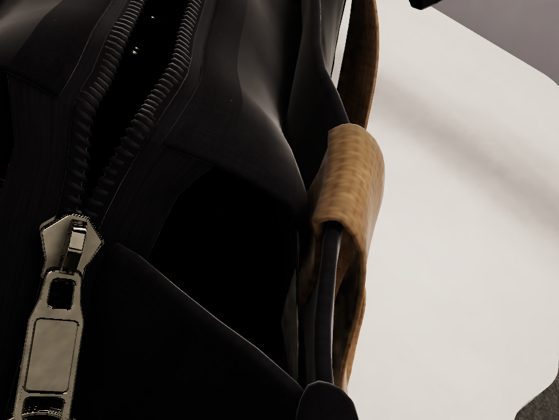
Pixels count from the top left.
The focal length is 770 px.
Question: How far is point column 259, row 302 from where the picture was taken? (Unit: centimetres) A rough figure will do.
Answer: 36

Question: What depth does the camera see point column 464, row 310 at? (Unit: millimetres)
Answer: 435

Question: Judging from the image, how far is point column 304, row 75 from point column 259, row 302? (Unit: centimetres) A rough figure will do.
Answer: 21

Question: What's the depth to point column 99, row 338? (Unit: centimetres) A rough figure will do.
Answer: 13

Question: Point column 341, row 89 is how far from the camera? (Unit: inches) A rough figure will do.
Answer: 10

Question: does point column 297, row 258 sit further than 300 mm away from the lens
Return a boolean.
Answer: false

